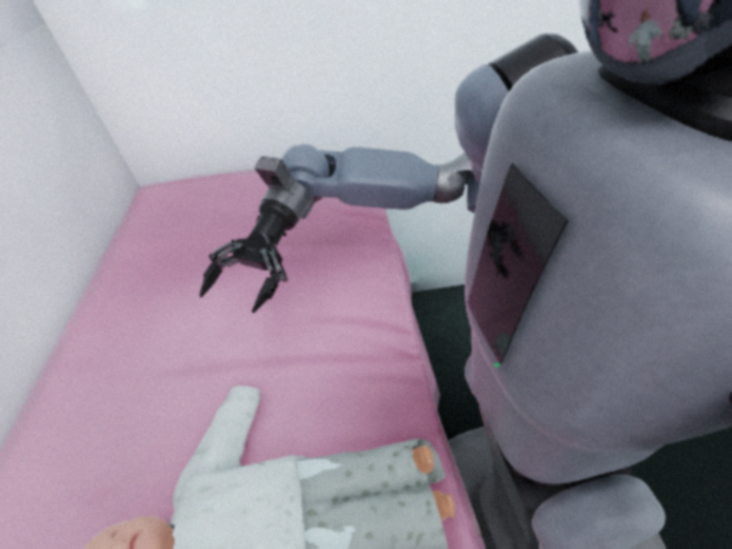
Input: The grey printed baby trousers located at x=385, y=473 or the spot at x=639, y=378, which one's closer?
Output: the spot at x=639, y=378
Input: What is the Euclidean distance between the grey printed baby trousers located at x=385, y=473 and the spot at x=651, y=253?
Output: approx. 512 millimetres
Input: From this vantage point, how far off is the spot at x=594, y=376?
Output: approx. 252 millimetres
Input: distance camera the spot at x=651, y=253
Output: approx. 197 millimetres
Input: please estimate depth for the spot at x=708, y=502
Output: approx. 1198 millimetres
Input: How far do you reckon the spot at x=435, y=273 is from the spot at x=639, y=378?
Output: approx. 1619 millimetres
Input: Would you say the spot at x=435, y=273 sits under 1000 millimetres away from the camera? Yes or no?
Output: no
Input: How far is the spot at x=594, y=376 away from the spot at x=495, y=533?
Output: approx. 842 millimetres
